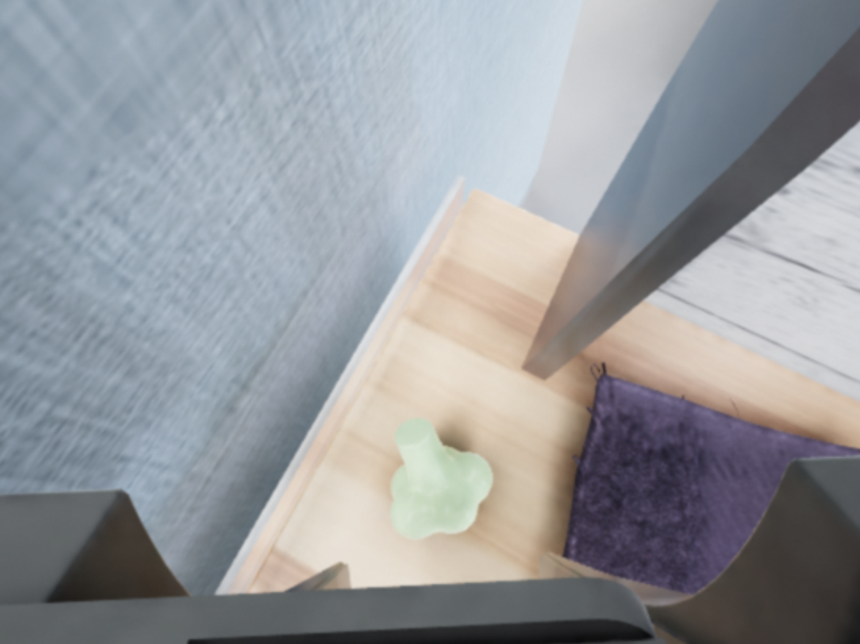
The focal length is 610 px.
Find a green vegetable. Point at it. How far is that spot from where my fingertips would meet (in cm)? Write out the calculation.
Where the fingertips would meet: pixel (444, 572), depth ≈ 15.1 cm
Green vegetable: pixel (449, 499), depth ≈ 18.4 cm
Forward = object depth − fingertip depth = 18.4 − 15.1 = 3.3 cm
Right of the fingertips ≈ 0.2 cm
Down from the fingertips ≈ -0.6 cm
Total distance = √(forward² + right² + down²) = √(3.3² + 0.2² + (-0.6)²) = 3.4 cm
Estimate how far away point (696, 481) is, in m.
0.20
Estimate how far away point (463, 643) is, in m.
0.04
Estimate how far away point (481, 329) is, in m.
0.23
